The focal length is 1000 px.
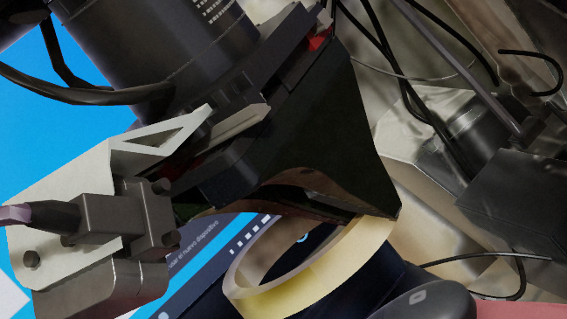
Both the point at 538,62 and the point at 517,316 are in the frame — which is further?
the point at 538,62

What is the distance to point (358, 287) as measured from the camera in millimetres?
688

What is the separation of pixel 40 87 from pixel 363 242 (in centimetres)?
15.8

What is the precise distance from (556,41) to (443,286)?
1.112 ft

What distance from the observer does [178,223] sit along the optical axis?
359 mm

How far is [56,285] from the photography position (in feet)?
1.054

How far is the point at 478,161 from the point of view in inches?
35.12

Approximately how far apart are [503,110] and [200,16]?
0.372 metres

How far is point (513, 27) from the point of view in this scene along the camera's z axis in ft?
2.923

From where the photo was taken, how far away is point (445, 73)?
41.07 inches

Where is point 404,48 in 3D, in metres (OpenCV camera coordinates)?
(0.124, -0.114, 1.027)

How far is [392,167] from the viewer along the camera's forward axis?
96.0 cm

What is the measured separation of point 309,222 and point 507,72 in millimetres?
565

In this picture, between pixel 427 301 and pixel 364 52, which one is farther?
pixel 364 52

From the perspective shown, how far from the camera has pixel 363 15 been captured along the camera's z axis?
39.80 inches

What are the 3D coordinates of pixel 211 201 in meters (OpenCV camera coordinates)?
(-0.025, 0.014, 0.347)

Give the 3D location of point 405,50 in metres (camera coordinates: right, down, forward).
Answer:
(0.126, -0.112, 1.028)

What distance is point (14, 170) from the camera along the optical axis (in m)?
0.656

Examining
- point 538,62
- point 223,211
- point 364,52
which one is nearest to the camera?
point 223,211

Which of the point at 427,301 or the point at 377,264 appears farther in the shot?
the point at 377,264

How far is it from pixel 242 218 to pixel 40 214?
434mm

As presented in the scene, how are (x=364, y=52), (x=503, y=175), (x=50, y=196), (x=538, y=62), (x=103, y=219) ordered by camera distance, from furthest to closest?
(x=364, y=52) > (x=538, y=62) > (x=503, y=175) > (x=50, y=196) > (x=103, y=219)

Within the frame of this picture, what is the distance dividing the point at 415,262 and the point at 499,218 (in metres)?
0.328
